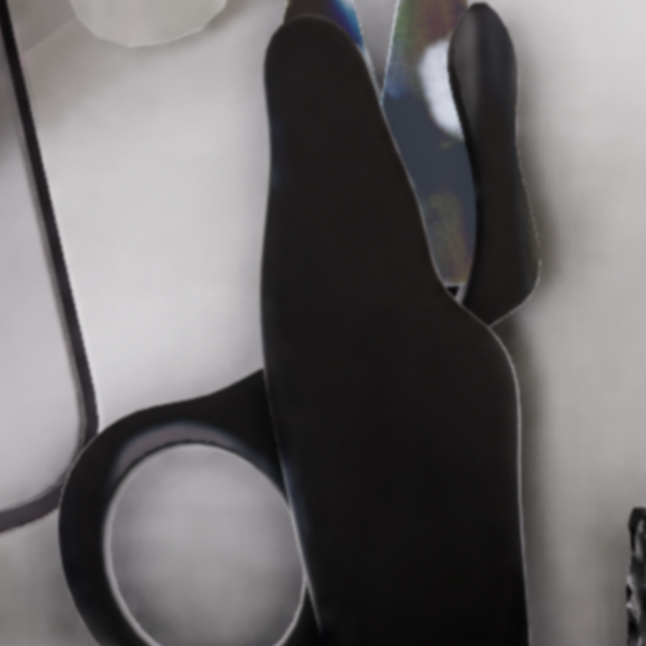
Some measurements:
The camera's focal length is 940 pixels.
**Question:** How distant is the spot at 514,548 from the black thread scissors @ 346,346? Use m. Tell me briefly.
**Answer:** Straight-line distance, the black thread scissors @ 346,346 to the spot at 514,548: 0.027 metres.

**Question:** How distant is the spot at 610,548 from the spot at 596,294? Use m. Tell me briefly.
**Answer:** Straight-line distance, the spot at 596,294 to the spot at 610,548: 0.030 metres.

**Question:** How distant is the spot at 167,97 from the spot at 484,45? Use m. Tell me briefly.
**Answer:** Straight-line distance, the spot at 484,45 to the spot at 167,97: 0.040 metres.

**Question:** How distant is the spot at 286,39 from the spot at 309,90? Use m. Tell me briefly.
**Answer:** Straight-line distance, the spot at 309,90 to the spot at 286,39: 0.007 metres.

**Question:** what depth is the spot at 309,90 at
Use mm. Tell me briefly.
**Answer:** The spot at 309,90 sits 106 millimetres from the camera.

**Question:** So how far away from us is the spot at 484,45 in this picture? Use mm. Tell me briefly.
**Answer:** The distance between the lens and the spot at 484,45 is 111 millimetres.

